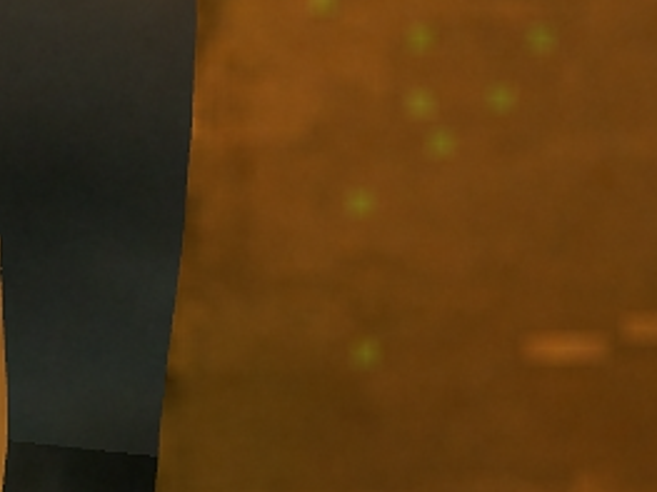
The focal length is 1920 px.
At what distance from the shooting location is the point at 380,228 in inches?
6.36

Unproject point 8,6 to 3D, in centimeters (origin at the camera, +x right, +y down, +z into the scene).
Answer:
(-4.5, -3.4, 26.9)

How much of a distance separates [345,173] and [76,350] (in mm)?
237

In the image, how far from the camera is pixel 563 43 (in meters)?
0.169

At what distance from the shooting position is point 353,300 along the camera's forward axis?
0.160 m

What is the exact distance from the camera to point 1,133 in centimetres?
30.4

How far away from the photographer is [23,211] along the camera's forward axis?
0.331 m

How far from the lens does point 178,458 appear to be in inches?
6.19

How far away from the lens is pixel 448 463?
6.29 inches

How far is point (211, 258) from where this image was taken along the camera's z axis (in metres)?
0.159

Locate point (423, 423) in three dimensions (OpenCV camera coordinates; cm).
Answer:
(0.8, 1.5, 16.0)

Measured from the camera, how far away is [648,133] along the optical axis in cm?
16.7

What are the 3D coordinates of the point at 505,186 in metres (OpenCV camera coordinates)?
(0.015, -0.005, 0.164)
